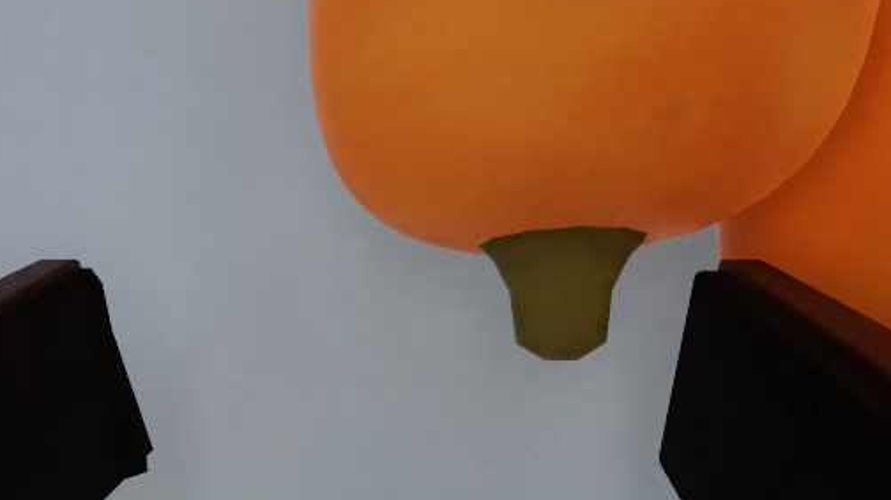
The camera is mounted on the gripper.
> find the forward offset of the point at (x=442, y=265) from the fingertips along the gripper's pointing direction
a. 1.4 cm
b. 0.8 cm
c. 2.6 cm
c. 2.6 cm
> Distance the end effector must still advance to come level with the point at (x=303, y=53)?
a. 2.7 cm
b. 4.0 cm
b. 4.0 cm
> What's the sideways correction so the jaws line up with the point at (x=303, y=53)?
left 1.6 cm
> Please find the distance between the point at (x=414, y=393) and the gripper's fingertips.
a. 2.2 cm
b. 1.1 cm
a. 2.2 cm
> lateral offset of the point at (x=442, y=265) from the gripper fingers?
right 0.6 cm
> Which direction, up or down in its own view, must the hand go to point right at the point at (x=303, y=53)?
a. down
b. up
b. up
